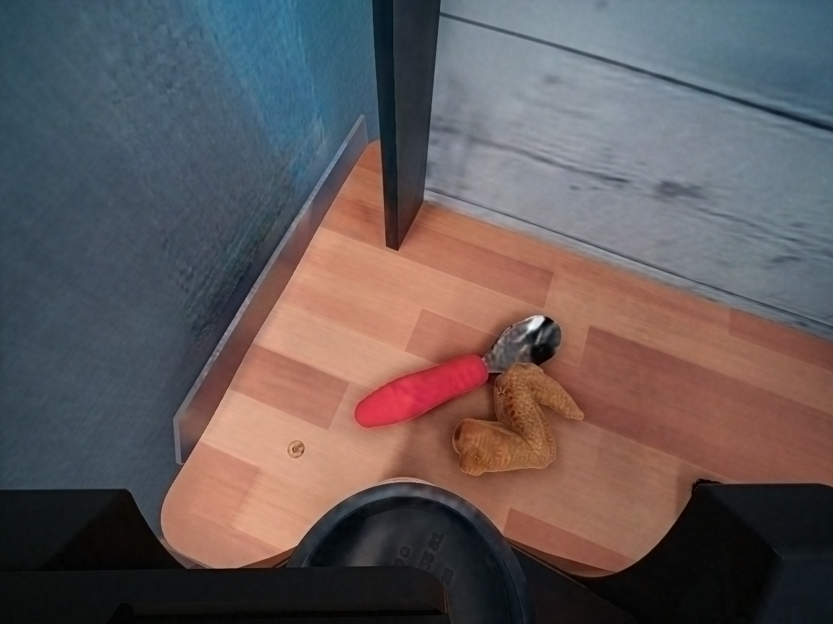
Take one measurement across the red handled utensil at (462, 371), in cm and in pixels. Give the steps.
True span ≈ 13.0 cm
Opposite edges: (355, 418), (560, 330)
Span in the image = √((560 − 355)² + (418 − 330)²) = 223 px
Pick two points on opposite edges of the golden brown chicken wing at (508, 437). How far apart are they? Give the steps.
True span ≈ 6.6 cm
Opposite edges: (478, 475), (556, 381)
Span in the image = √((556 − 478)² + (475 − 381)²) = 122 px
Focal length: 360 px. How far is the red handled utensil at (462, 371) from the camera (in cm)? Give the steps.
Depth = focal length × true span ÷ span in the image = 360 × 13.0 ÷ 223 = 21.0 cm
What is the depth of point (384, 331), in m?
0.221
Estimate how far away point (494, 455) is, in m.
0.175
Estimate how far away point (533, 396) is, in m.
0.196
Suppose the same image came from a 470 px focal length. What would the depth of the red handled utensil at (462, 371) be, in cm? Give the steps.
Depth = focal length × true span ÷ span in the image = 470 × 13.0 ÷ 223 = 27.4 cm
